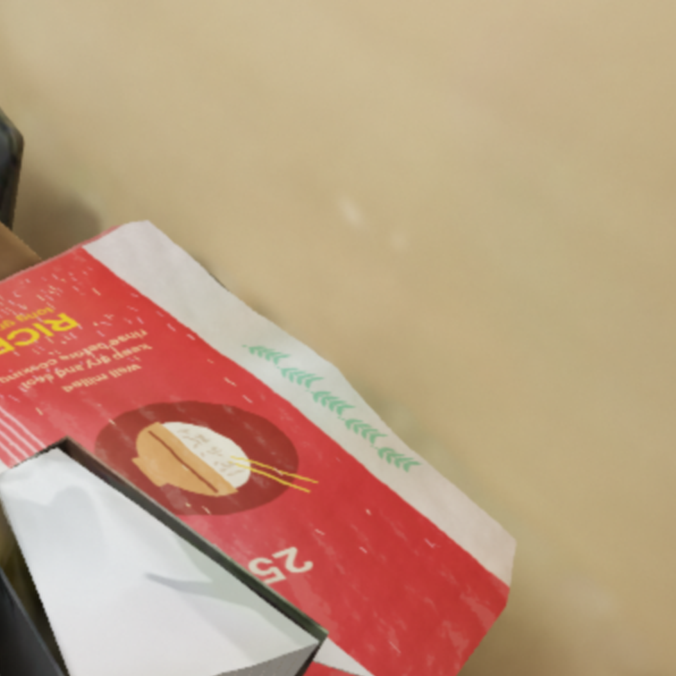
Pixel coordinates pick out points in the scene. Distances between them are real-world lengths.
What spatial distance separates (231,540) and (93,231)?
2.814ft

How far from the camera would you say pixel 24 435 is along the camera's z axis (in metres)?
1.036

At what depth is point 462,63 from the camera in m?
1.194

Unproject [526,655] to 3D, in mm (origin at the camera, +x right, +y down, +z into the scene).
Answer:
(271, 461, 1478)

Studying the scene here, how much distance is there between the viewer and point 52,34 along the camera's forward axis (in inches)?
63.19

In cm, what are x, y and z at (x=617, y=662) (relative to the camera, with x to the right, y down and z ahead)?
(37.4, 43.8, 138.3)

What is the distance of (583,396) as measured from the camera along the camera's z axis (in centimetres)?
126.2

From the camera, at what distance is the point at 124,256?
4.406 feet

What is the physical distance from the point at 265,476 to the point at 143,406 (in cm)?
16.1

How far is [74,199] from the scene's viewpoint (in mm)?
1728

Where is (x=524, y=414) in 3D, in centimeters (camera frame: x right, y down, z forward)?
(24.0, 9.9, 132.4)

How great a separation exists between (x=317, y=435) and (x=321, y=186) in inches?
14.72

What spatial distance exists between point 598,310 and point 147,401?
53.9 cm

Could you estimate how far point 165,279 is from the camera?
1335mm

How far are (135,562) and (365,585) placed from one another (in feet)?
1.356

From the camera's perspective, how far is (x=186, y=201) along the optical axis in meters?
1.558

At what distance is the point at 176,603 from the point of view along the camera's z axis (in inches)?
27.30
